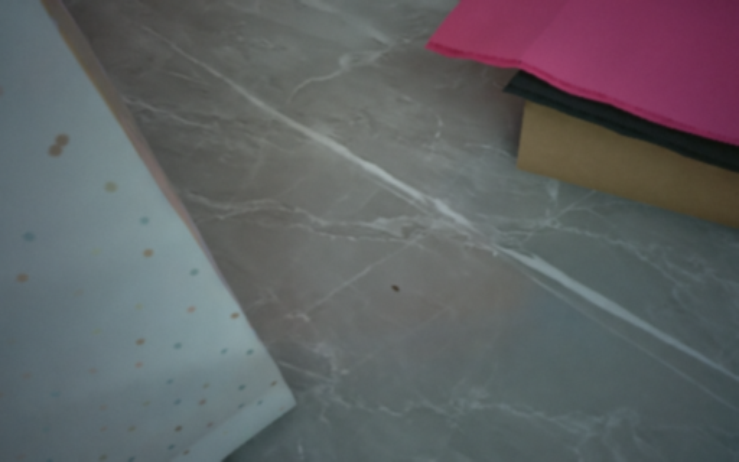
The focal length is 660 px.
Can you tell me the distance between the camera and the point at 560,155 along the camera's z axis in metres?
0.270

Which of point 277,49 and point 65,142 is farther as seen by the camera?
point 277,49

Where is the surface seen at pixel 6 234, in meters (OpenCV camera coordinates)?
(-0.063, 0.001, 0.113)

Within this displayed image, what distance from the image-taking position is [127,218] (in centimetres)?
12.6

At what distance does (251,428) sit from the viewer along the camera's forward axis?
0.229 meters

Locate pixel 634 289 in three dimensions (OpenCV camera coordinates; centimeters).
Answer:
(10.2, 2.2, 25.2)

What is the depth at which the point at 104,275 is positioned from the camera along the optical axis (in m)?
0.134

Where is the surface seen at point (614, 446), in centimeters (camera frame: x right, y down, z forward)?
(8.3, 7.3, 22.2)

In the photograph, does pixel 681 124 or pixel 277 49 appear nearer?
pixel 681 124

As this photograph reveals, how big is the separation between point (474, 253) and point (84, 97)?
0.618 ft

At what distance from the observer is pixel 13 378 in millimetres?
140

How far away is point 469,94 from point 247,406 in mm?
183

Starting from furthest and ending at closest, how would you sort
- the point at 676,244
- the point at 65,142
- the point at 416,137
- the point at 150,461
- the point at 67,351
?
the point at 416,137 > the point at 676,244 > the point at 150,461 > the point at 67,351 > the point at 65,142

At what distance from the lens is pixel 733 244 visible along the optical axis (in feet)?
0.847

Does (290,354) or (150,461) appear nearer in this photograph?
(150,461)

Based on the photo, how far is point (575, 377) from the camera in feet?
0.774

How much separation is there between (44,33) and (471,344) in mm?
189

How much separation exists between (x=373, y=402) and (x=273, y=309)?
56mm

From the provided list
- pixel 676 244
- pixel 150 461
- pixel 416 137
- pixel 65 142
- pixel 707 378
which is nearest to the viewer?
pixel 65 142

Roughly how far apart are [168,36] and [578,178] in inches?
9.27

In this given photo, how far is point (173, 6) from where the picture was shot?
382mm

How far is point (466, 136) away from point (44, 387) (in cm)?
21.0

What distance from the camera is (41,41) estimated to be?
0.094 metres
